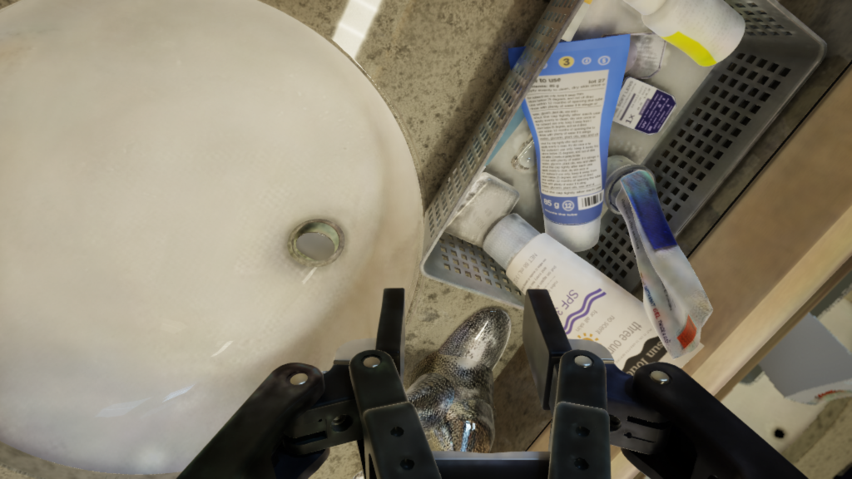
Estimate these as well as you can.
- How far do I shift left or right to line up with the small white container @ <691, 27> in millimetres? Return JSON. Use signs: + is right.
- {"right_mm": 134}
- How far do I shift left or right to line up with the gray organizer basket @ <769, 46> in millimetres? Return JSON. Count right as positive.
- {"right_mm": 201}
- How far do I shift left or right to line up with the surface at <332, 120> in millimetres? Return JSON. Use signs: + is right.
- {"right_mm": -95}
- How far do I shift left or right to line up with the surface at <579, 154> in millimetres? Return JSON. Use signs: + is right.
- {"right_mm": 87}
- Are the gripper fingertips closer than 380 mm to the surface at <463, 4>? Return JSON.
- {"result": true}
